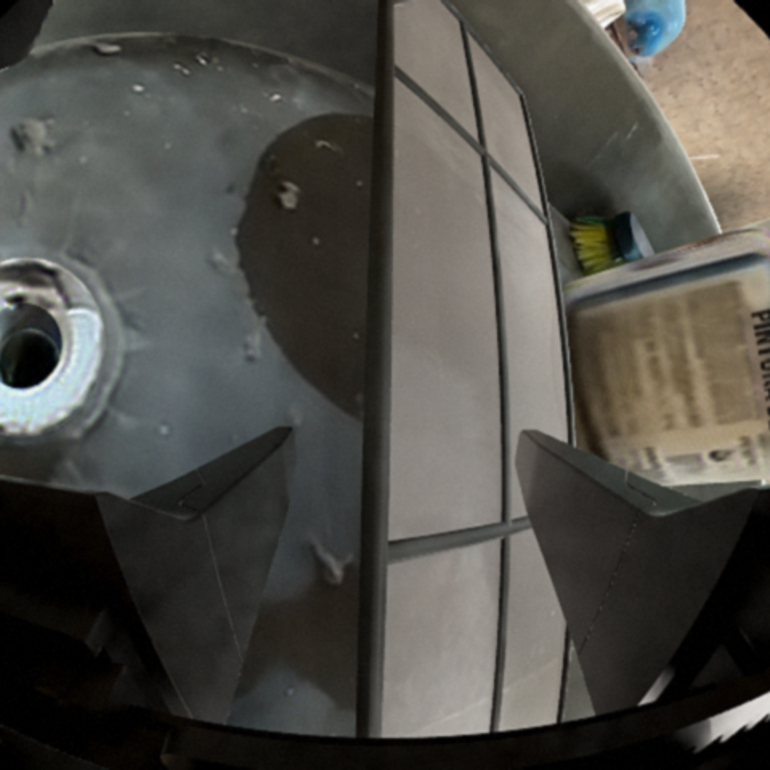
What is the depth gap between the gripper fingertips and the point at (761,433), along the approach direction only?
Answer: 62 mm along the approach axis.
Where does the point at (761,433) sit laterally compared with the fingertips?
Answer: Should be 198 mm right.
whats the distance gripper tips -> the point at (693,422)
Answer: The gap is 194 mm.
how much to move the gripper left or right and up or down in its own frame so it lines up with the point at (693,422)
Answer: Move the gripper 168 mm right and 38 mm down.
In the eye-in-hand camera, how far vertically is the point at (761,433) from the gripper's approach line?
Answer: Just 34 mm down.
